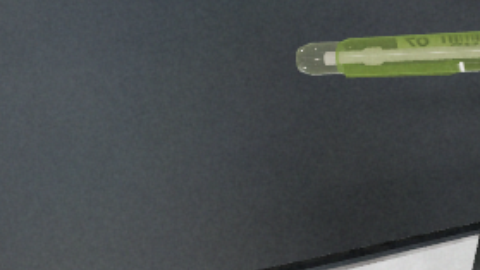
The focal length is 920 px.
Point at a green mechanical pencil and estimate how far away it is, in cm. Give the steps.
Location: (365, 54)
Opposite edges: (454, 33), (456, 72)
Apparent size = sqrt((456 - 454)**2 + (72 - 33)**2) = 39 px
Physical size ~ 1.1 cm
Depth = focal length * physical size / apparent size = 920 * 1.1 / 39 = 25.9 cm
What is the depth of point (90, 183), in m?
0.41
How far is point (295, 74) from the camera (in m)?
0.46
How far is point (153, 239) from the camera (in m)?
0.43
